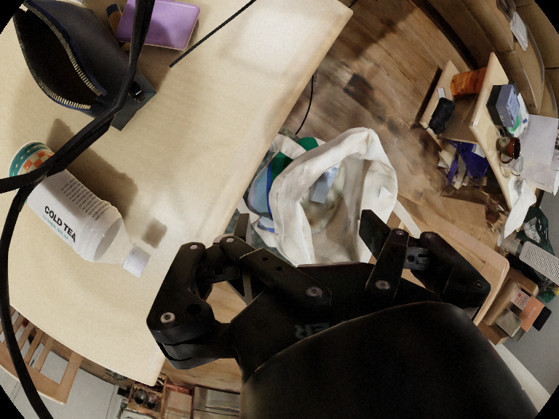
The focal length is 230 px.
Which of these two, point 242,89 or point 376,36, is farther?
point 376,36

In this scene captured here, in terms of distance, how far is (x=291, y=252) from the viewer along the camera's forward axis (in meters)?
0.370

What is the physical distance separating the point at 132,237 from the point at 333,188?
1.588 ft

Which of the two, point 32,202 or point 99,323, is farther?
point 99,323

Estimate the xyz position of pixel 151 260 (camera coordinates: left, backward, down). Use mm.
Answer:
(158, -246, 62)

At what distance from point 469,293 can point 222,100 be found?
0.791 feet

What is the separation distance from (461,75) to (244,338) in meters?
1.503

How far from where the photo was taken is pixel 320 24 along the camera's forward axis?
0.622 feet

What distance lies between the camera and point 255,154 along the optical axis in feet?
0.750

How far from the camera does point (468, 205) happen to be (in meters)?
1.056

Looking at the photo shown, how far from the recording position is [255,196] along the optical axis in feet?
1.641

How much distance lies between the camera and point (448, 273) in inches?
3.45

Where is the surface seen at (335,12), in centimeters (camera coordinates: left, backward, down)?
(-6.4, -18.5, -22.6)

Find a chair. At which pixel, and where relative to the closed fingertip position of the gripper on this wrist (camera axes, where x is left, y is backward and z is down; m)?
(72,362), offset (0.585, -0.157, 0.412)

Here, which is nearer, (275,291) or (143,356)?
(275,291)

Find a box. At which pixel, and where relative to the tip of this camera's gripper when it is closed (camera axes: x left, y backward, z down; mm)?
(496, 118), offset (-929, -435, -405)

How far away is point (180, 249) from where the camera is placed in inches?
4.13

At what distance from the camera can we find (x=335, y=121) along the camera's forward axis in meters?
0.981

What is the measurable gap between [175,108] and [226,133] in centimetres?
6.0
